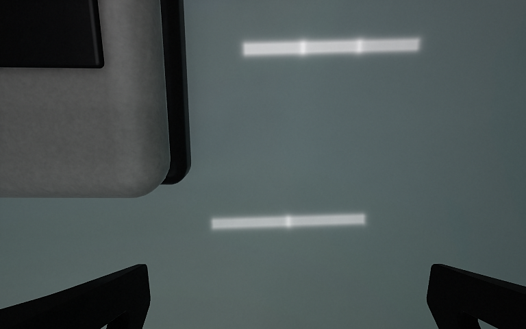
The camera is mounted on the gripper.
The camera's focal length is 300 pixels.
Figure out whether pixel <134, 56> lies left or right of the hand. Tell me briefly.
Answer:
Pixel <134, 56>? left.
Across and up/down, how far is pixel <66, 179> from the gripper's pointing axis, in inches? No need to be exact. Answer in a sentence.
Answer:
The gripper should go 8in left and 1in down.
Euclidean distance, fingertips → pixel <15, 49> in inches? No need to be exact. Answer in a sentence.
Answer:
The gap is 12in.
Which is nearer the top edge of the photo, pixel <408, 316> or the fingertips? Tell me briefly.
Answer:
The fingertips are nearer the top of the photo than pixel <408, 316>.
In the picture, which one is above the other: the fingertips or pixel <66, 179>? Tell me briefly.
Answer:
Pixel <66, 179> appears above the fingertips in the picture.
